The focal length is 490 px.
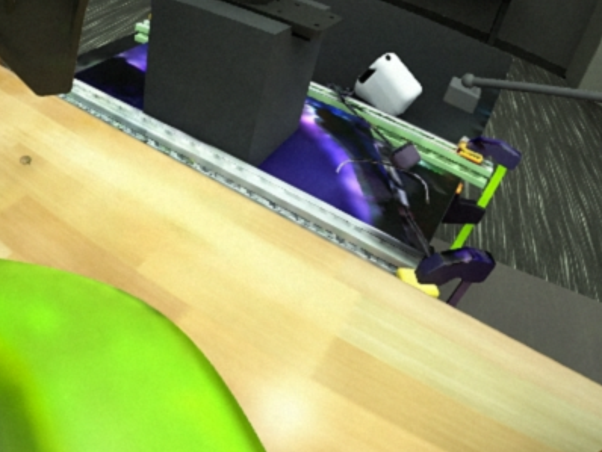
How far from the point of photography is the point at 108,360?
0.070 m

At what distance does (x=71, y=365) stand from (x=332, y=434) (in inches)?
4.46

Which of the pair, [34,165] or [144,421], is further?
[34,165]

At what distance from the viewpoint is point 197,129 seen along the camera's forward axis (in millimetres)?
503

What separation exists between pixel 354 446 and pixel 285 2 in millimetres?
440

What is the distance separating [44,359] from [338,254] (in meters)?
0.167

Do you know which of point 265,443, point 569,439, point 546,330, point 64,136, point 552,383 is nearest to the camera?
point 265,443

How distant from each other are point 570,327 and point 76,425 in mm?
1953

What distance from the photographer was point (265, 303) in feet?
0.629

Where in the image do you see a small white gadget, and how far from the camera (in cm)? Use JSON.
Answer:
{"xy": [387, 79], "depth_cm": 69.7}

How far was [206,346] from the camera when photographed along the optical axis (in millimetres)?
170

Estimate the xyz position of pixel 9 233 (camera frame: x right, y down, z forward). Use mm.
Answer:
(-122, 5, 180)

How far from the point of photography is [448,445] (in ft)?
0.535

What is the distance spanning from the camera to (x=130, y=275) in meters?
0.184

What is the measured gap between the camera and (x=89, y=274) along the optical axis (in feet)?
0.585

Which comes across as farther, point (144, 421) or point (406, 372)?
point (406, 372)

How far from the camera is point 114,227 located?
0.653 ft

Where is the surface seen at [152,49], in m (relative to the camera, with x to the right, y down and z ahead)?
(-0.153, -0.184, 0.467)
